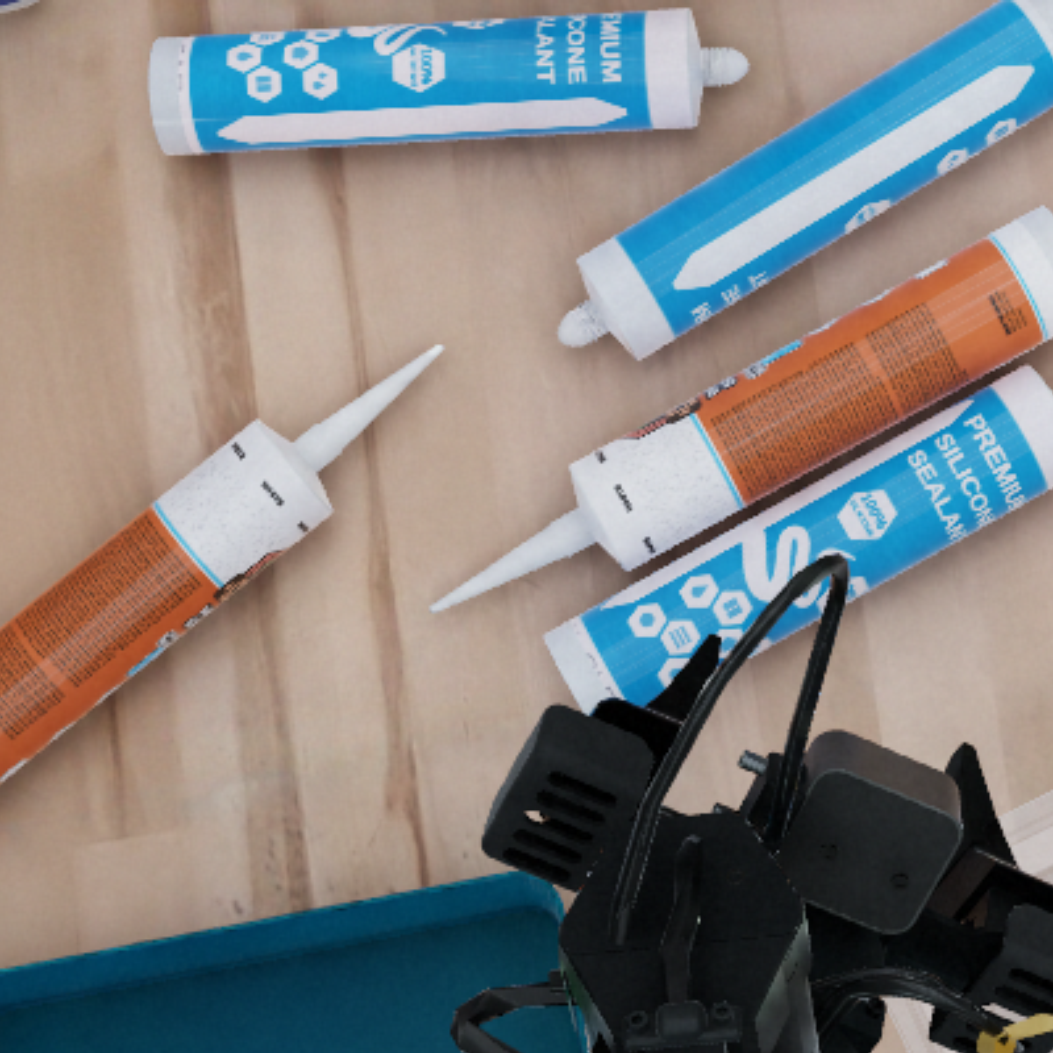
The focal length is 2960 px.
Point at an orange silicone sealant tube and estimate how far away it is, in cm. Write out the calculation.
Pixel: (970, 290)
Edge pixels: (724, 379), (783, 486)
Size in the image = √((783 − 724)² + (486 − 379)²) = 122 px
Real size ≈ 4.8 cm
Depth = focal length × real size ÷ size in the image = 2960 × 4.8 ÷ 122 = 116.5 cm
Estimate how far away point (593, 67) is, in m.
1.18
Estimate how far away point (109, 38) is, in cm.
124.9
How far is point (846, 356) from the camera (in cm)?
115.5
